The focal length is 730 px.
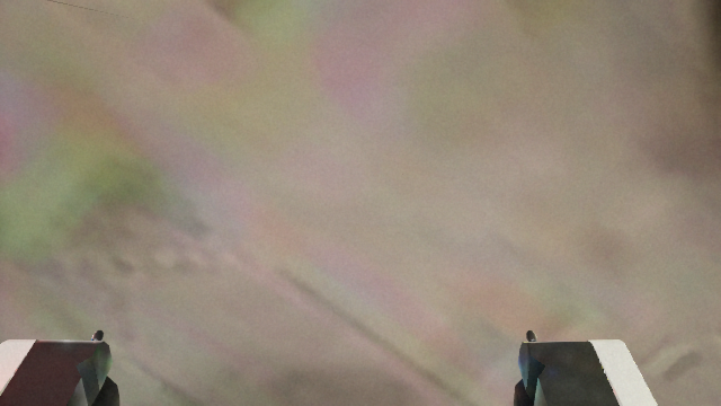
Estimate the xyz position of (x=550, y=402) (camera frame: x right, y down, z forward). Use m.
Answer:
(0.025, 0.026, 0.095)

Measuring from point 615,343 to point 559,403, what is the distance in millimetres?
17

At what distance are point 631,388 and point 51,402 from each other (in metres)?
0.077

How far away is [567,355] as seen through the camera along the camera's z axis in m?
0.104

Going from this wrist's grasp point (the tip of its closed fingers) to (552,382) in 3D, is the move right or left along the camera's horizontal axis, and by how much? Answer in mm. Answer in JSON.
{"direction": "right", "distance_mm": 33}

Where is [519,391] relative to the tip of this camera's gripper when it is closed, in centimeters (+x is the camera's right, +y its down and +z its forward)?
(3.2, 0.3, -0.1)

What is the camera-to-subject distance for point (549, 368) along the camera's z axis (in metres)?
0.101

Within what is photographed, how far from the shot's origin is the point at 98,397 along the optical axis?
11.0cm

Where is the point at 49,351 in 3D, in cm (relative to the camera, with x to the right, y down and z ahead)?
(-4.5, 2.1, 10.5)

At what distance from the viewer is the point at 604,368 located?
0.332 ft

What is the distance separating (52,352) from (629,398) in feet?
0.263

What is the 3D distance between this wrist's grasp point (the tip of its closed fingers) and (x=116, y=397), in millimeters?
32

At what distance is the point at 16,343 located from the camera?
0.348ft

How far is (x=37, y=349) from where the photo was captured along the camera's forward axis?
0.344 feet

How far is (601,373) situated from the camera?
0.329 feet

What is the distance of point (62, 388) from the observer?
98mm

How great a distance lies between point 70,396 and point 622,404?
7.3cm

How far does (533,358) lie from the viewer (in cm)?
10.3

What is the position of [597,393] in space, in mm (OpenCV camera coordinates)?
(32, 25, 97)
